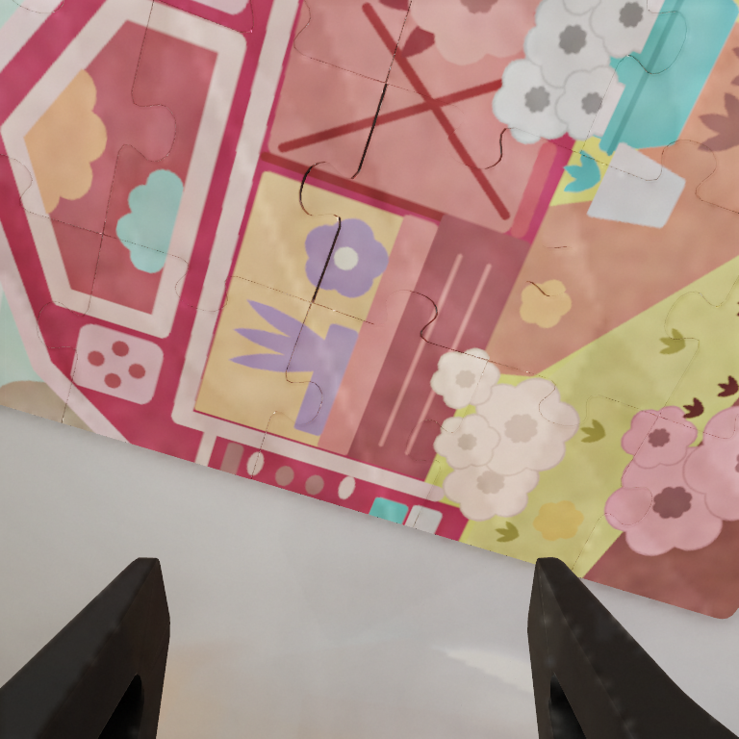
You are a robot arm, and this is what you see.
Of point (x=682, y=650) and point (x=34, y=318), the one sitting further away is point (x=682, y=650).
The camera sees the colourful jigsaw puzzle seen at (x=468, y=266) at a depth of 0.195 m.
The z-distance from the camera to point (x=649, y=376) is 0.206 m.
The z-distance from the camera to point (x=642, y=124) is 0.181 m.
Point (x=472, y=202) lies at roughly 0.189 m from the camera.
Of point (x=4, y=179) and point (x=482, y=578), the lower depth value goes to point (x=4, y=179).
